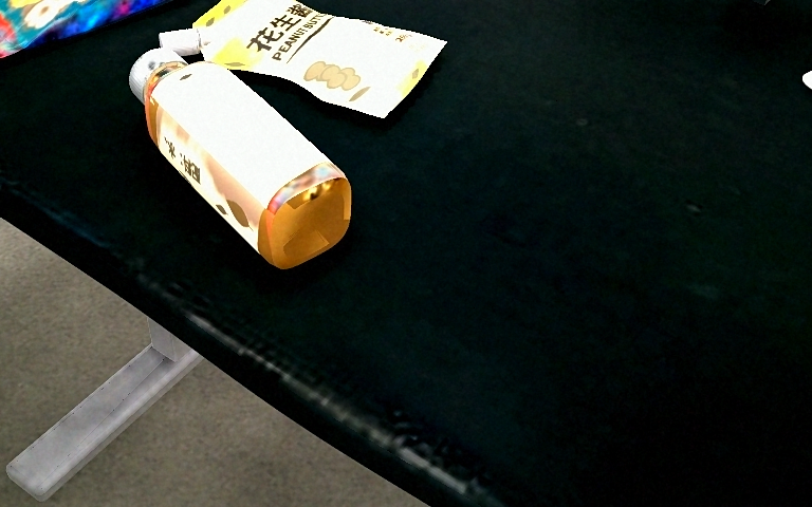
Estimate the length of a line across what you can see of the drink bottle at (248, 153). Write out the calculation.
Physical span ≈ 6.9 cm
Endpoints: (204, 198), (284, 118)
Span in pixels = sqrt((284 - 204)^2 + (198 - 118)^2) = 113 px
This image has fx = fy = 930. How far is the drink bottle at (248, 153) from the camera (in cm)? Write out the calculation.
Distance = focal length * physical span / span in pixels = 930 * 6.9 / 113 = 56.8 cm
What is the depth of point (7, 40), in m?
0.682
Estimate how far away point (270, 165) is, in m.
0.525
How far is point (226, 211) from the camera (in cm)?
55.0
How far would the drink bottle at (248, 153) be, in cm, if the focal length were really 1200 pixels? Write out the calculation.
Distance = focal length * physical span / span in pixels = 1200 * 6.9 / 113 = 73.3 cm
